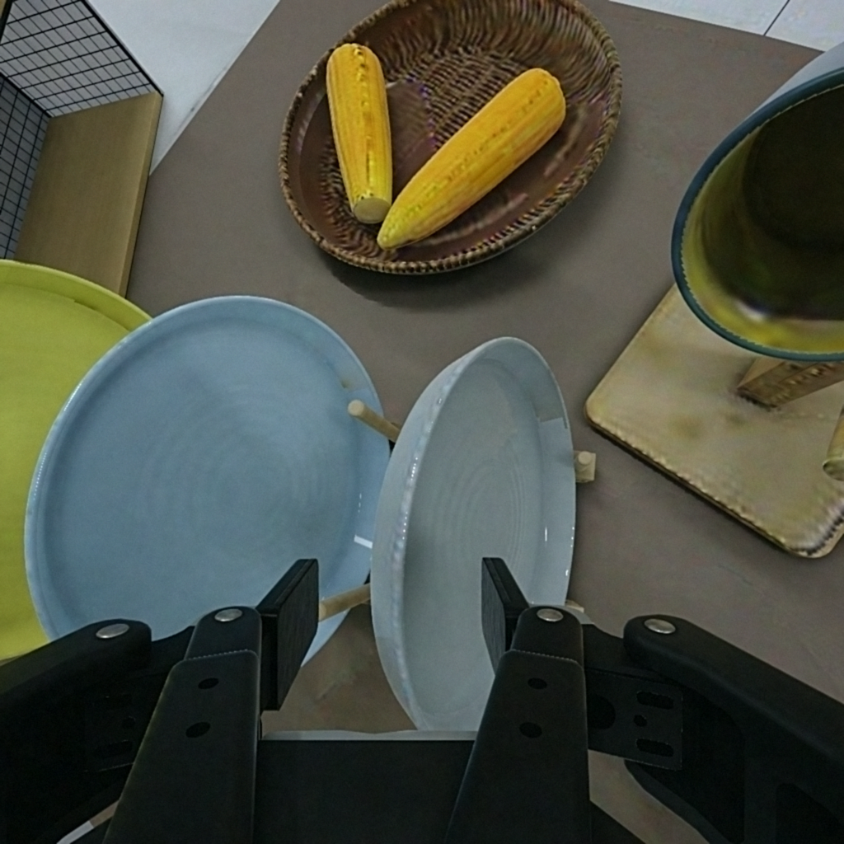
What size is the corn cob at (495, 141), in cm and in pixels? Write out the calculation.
Actual size ≈ 17.4 cm
Edge pixels: (383, 248), (558, 83)
Size in the image = √((558 - 383)² + (248 - 83)²) = 241 px
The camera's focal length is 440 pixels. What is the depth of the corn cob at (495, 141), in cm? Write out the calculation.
Depth = focal length × actual size / size in the image = 440 × 17.4 / 241 = 31.8 cm
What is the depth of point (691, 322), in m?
0.303
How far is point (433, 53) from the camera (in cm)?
41.3
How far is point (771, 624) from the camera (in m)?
0.266
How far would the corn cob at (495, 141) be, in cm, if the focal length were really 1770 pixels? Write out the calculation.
Depth = focal length × actual size / size in the image = 1770 × 17.4 / 241 = 127.8 cm
